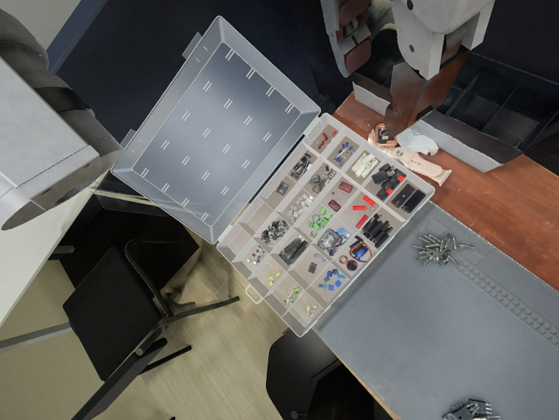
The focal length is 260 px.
* **the white paper at (406,141) to the clear plastic organizer box at (261,213) straight line (millimeters):** 296
* **far object the white paper at (406,141) vs the clear plastic organizer box at (261,213):** clear plastic organizer box
* **the spot at pixel (471,248) vs the black chair at (105,328) nearer camera:** spot at pixel (471,248)
* **the clear hinged organizer lid at (239,126) z-depth (millimeters):** 475
* **the spot at pixel (93,30) → the clear hinged organizer lid at (239,126) length (millimeters):** 386
* **estimated depth of the black rectangular block at (404,196) (millimeters):** 432
* **depth offset the spot at pixel (455,409) relative to the spot at pixel (24,198) (millimeters):** 250
